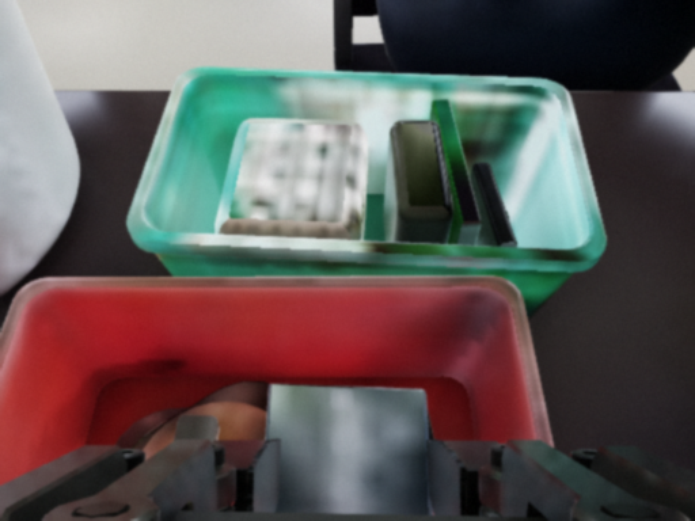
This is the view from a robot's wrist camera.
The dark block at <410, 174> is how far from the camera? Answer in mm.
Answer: 201 mm
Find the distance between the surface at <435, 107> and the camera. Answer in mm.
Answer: 223 mm
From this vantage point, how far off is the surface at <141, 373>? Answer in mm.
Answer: 215 mm
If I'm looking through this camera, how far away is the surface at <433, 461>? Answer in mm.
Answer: 141 mm
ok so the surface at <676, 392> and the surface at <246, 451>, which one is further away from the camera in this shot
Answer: the surface at <676, 392>
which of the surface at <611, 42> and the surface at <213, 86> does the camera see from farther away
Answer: the surface at <611, 42>
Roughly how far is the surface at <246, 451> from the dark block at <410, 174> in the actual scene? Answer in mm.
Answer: 112 mm
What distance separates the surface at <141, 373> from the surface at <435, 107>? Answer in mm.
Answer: 145 mm
